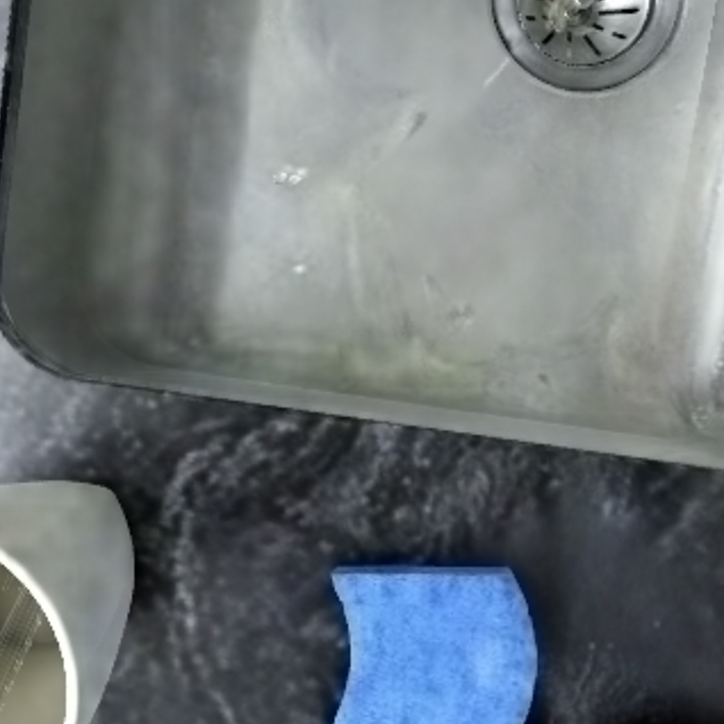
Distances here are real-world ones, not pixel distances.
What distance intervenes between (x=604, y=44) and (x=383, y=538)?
35.2 centimetres

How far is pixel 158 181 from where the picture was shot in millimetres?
415

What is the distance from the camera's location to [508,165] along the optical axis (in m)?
0.437

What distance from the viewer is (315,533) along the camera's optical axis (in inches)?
11.10

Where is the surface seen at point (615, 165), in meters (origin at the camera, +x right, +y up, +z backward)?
(0.153, 0.119, -0.443)

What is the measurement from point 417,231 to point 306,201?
0.231 feet

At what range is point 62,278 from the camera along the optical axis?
360mm

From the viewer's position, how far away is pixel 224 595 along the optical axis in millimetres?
279

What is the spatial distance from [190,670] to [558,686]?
0.156m

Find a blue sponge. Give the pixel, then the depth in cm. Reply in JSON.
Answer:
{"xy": [454, 702], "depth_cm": 25.0}

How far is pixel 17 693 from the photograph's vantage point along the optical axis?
9.26 inches

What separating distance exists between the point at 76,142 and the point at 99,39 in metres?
0.061

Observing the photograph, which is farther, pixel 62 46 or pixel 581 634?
pixel 62 46

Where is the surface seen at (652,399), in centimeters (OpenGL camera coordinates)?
(17.6, -2.5, -43.5)

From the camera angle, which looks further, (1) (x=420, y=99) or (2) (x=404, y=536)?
(1) (x=420, y=99)

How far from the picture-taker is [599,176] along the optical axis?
0.442 meters

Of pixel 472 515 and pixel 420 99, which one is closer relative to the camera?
pixel 472 515

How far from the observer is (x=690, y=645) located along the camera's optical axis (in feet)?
0.970
